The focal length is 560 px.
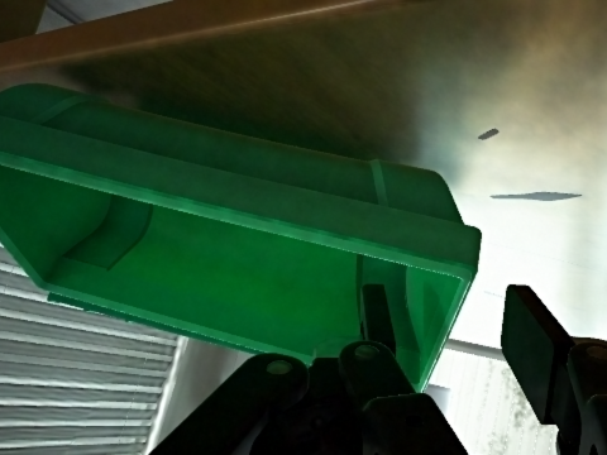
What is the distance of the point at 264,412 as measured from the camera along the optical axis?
102 mm

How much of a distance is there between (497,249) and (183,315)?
123 millimetres

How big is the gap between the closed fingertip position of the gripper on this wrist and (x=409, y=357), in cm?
2.4

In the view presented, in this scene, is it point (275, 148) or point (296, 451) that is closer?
point (296, 451)

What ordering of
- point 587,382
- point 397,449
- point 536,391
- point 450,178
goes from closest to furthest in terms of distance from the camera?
point 397,449, point 587,382, point 536,391, point 450,178

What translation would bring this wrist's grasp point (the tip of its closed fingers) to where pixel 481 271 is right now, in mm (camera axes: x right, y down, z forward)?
(45, -4, 103)

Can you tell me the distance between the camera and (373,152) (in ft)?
0.510

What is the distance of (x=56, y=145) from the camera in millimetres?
138

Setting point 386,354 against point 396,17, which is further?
point 386,354

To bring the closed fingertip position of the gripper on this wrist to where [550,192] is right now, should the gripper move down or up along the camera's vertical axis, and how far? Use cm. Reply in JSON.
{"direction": "up", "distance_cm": 3.5}

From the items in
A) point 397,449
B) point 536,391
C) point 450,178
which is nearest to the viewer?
point 397,449

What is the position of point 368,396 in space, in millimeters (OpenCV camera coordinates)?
(12, 31, 102)

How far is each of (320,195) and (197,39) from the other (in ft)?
0.139

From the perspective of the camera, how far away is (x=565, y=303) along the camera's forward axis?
290mm

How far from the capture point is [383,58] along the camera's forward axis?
10.7 centimetres

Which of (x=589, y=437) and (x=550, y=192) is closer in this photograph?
(x=589, y=437)

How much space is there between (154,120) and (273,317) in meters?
0.076

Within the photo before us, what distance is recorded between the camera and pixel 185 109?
0.163 m

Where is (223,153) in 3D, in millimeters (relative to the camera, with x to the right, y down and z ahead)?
(-20, -18, 142)

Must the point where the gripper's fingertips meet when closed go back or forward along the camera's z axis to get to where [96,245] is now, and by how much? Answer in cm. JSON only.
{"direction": "forward", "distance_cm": 4.4}

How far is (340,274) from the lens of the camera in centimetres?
19.4

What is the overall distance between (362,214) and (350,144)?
0.119 feet

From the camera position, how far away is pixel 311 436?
11.3cm

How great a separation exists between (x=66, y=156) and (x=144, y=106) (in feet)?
0.133

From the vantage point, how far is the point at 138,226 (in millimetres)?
209

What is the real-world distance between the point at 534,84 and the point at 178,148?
0.279 ft

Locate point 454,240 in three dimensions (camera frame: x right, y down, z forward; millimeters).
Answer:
(33, 3, 120)
